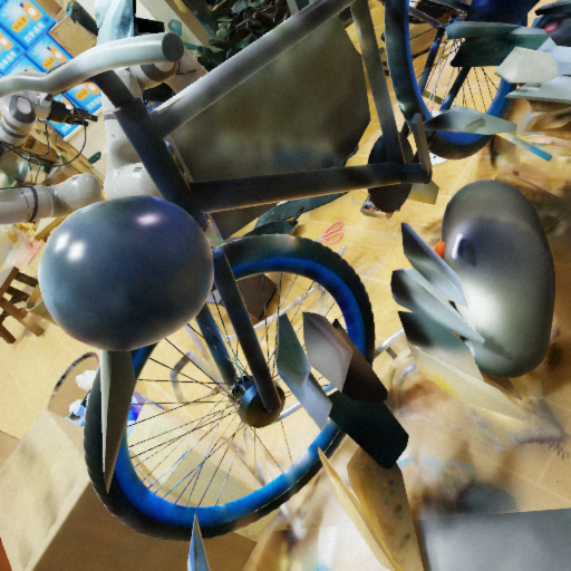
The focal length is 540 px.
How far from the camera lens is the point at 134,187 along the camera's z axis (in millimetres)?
1411

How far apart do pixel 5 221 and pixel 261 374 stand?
1.129 metres

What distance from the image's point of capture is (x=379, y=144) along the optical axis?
1.188m

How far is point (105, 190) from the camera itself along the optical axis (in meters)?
1.539

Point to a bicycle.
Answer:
(247, 146)

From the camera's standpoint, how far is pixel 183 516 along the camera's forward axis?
1.045 metres

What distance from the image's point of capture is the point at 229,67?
2.699 ft

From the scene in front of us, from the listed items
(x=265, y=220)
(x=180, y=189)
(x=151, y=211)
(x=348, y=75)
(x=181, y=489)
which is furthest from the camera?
(x=265, y=220)

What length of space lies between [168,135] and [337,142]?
443 millimetres

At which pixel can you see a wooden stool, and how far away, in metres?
[5,284], 2.747 metres

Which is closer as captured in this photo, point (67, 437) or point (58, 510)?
point (58, 510)

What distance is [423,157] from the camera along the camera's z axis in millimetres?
1119

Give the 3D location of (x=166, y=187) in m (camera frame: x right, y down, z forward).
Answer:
(-0.172, -0.141, 0.786)

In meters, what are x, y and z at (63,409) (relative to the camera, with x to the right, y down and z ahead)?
(-0.802, 0.448, 1.961)

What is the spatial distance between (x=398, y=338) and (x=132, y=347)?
0.777 metres

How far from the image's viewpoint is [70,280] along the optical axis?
595 mm

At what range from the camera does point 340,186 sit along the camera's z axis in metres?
1.056

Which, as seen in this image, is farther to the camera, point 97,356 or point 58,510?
point 97,356

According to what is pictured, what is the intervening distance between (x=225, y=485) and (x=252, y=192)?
0.685 metres
